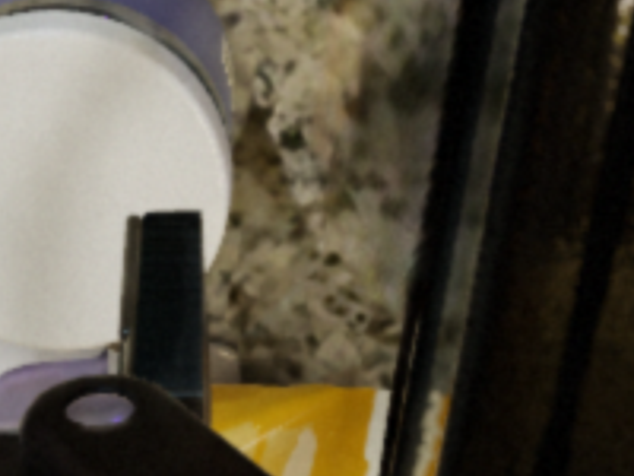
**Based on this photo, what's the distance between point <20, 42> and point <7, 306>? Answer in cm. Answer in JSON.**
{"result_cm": 5.3}

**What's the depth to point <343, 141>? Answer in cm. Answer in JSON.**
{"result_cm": 39.2}

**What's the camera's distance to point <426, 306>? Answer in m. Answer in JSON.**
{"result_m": 0.426}

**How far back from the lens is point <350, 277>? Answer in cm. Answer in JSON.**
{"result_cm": 40.6}

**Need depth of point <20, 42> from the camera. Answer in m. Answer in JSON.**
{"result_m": 0.295}

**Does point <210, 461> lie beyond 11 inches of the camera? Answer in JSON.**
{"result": false}

